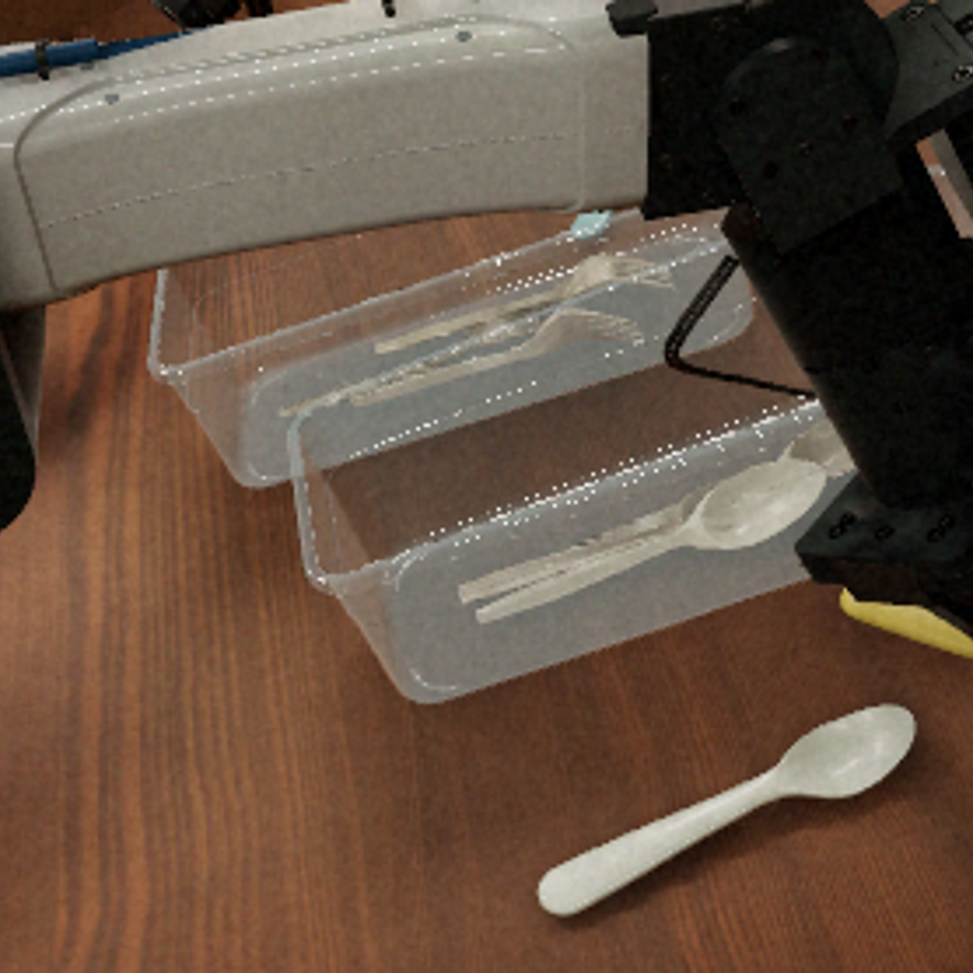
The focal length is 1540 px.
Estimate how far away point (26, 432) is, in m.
0.438
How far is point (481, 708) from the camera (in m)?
0.701
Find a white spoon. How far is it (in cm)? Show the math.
Position in the image: (824, 768)
Edge pixels: (546, 907), (916, 721)
Span in the image = √((916 - 546)² + (907 - 721)²) = 414 px
Real span ≈ 15.8 cm
Depth = focal length · real span / span in the image = 1540 · 15.8 / 414 = 58.8 cm
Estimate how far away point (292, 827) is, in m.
0.699
